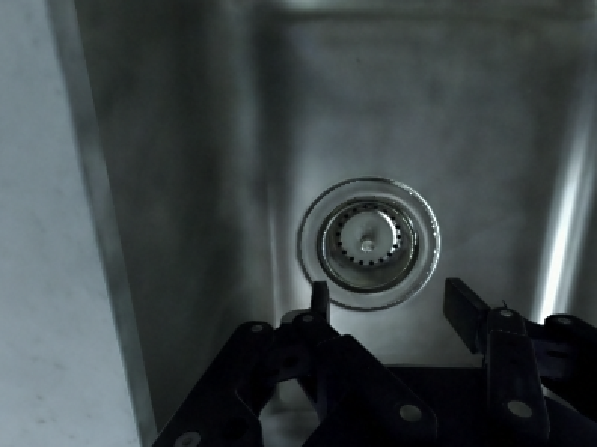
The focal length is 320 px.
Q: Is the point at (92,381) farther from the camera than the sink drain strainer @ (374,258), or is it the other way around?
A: That would be the sink drain strainer @ (374,258).
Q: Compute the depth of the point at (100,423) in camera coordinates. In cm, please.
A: It's 13.9 cm away.
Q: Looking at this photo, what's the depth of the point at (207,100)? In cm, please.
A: I'd say 22.5 cm.
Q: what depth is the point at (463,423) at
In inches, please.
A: The camera is 2.8 in from the point at (463,423).
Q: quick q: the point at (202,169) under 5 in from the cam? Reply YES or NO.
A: NO
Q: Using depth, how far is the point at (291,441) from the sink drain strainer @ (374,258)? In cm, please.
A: Estimated: 19.2 cm.
